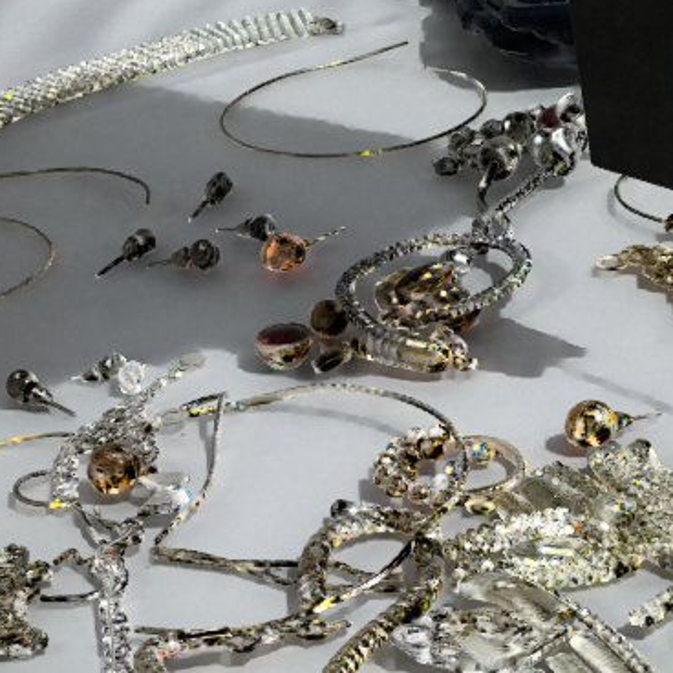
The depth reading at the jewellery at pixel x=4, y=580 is forty-two centimetres.
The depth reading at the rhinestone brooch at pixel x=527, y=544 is forty-two centimetres.
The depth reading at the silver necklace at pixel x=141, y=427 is forty-eight centimetres.
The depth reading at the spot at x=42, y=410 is forty-nine centimetres.
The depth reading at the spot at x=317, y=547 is forty-two centimetres.
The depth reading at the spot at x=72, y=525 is forty-five centimetres.
